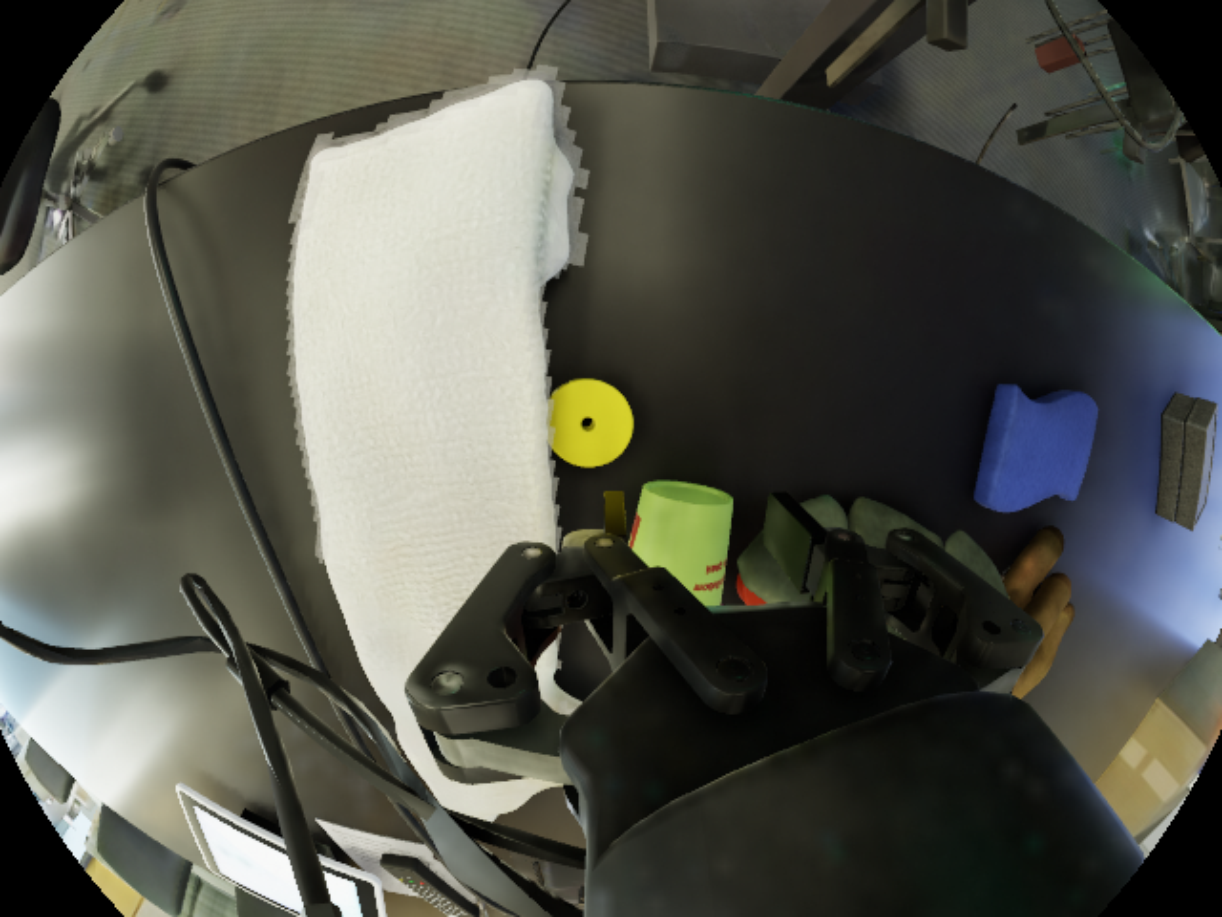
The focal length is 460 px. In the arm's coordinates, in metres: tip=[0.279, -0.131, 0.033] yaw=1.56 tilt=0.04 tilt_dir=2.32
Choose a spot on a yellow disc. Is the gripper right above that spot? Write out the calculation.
Yellow disc: at (608, 411)
Going straight down, the gripper lands at: (686, 494)
Gap right in the image ≈ -0.032 m
Gap up in the image ≈ 0.034 m
Image right, in the arm's axes = (cos(yaw), sin(yaw)) = (cos(1.56), sin(1.56)) = (0.011, 1.000)
Image up, in the arm's axes = (-sin(yaw), cos(yaw)) = (-1.000, 0.011)
Move = gap right × image right + gap up × image up = -0.032 × (0.011, 1.000) + 0.034 × (-1.000, 0.011) = (-0.034, -0.032) m
Target = tip + move = (0.279, -0.131) + (-0.034, -0.032) = (0.245, -0.163) m
Length of the move = √((-0.034)² + (-0.032)²) = 0.047 m
Lined up (within 0.02 m)? 0.047 ≥ 0.02, so no
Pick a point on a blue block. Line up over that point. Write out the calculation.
Blue block: at (1020, 436)
Going straight down, the gripper lands at: (686, 494)
Gap right in the image ≈ 0.192 m
Gap up in the image ≈ 0.028 m
Image right, in the arm's axes = (cos(yaw), sin(yaw)) = (cos(1.56), sin(1.56)) = (0.011, 1.000)
Image up, in the arm's axes = (-sin(yaw), cos(yaw)) = (-1.000, 0.011)
Move = gap right × image right + gap up × image up = 0.192 × (0.011, 1.000) + 0.028 × (-1.000, 0.011) = (-0.026, 0.192) m
Target = tip + move = (0.279, -0.131) + (-0.026, 0.192) = (0.253, 0.061) m
Length of the move = √((-0.026)² + 0.192²) = 0.194 m
Lined up to begin with (within 0.02 m)? 0.194 ≥ 0.02, so no
